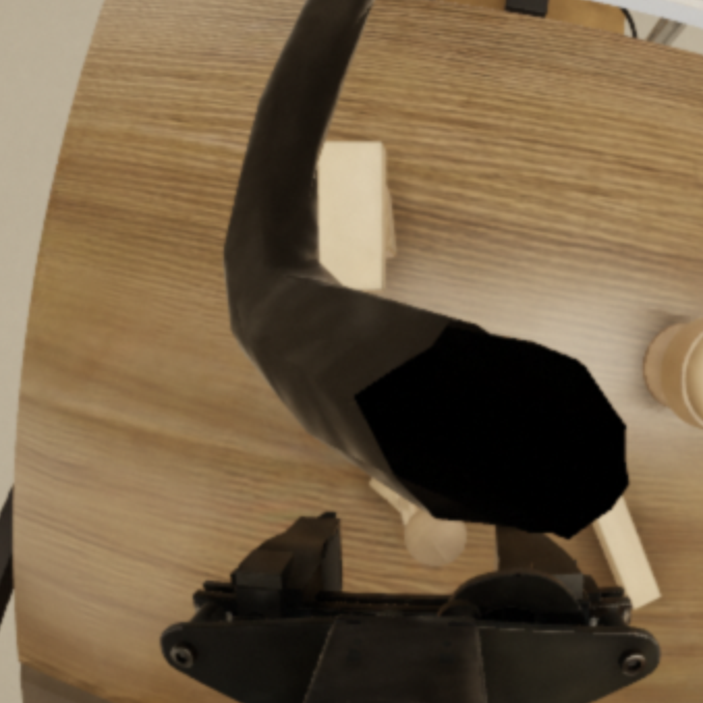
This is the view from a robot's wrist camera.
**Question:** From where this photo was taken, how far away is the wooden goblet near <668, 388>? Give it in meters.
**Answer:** Roughly 0.233 m

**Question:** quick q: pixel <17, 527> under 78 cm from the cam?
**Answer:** Yes

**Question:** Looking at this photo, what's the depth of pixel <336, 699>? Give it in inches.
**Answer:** Roughly 3.6 in

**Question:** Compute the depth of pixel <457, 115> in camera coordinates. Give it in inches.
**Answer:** Roughly 11.1 in

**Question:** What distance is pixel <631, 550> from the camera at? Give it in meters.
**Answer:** Roughly 0.254 m

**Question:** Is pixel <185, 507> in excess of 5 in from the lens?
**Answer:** Yes

